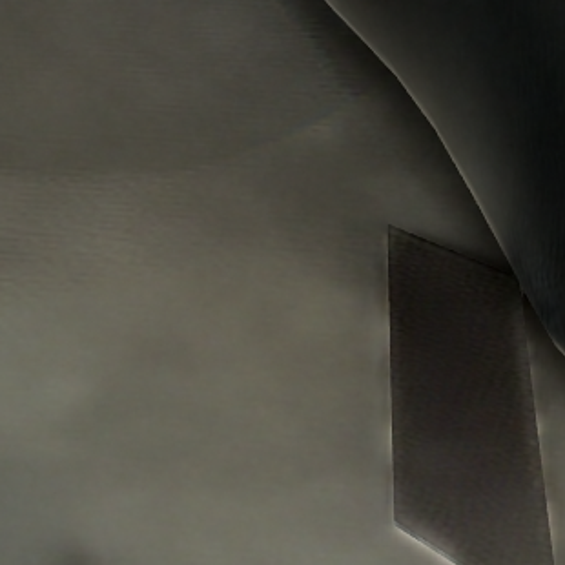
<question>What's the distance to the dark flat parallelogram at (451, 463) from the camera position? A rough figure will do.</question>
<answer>It's 48 cm away.</answer>
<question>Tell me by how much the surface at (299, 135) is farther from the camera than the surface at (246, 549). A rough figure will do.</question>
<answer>It's 8 cm farther away.</answer>
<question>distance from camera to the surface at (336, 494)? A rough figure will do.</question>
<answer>The camera is 47 cm from the surface at (336, 494).</answer>
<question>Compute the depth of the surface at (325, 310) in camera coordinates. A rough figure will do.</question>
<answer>51 cm.</answer>
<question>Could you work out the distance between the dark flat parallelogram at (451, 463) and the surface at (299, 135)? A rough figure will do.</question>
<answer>Best guess: 8 cm.</answer>
